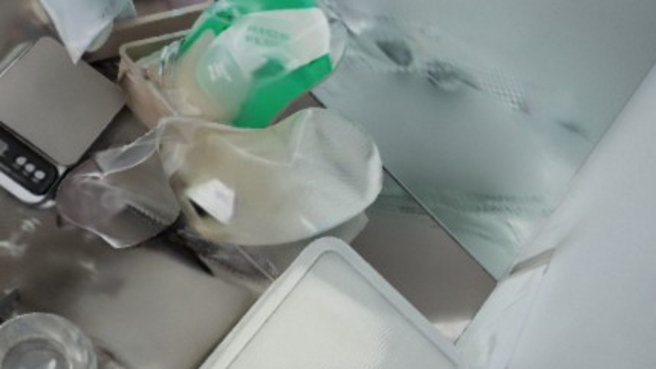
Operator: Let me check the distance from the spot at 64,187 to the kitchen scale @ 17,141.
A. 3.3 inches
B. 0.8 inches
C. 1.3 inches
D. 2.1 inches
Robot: A.
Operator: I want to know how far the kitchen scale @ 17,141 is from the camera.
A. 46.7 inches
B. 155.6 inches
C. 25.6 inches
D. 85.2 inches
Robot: A.
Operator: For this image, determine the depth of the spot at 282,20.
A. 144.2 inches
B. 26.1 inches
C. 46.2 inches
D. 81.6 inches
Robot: C.
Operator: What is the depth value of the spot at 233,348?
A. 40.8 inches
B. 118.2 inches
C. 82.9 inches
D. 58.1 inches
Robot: A.
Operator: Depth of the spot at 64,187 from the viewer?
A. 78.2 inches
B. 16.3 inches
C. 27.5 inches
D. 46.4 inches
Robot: D.
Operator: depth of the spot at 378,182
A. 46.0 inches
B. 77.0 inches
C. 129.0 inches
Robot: A.
